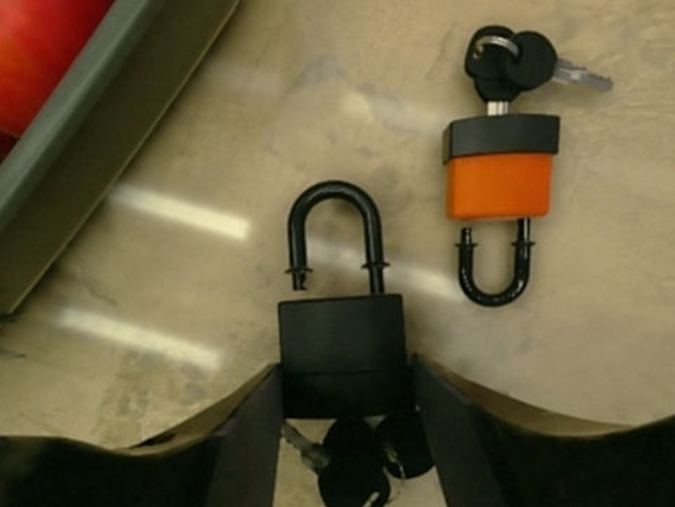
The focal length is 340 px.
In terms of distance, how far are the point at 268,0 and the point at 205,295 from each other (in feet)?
0.50

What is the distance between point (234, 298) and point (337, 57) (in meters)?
0.13

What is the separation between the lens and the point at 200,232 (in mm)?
177

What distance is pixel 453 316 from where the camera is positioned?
17.0cm

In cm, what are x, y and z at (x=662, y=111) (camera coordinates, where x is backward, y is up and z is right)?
(-17.6, 6.4, 15.2)

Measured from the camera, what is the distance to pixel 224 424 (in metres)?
0.08

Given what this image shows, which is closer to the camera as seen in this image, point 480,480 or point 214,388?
point 480,480

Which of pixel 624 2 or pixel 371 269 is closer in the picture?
pixel 371 269

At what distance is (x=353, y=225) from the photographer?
0.17m

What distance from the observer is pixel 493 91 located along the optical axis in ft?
0.53

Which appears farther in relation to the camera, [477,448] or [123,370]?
[123,370]

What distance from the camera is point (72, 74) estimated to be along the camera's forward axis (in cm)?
11.7

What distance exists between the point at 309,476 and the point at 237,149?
17.4cm

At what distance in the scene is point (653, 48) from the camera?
17.8 cm

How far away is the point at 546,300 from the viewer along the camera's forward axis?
169 millimetres

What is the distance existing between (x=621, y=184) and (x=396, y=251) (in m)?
0.11

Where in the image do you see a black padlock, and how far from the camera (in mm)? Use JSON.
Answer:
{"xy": [320, 364], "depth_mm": 131}

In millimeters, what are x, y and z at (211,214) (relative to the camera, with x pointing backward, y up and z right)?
(-178, 18, -66)
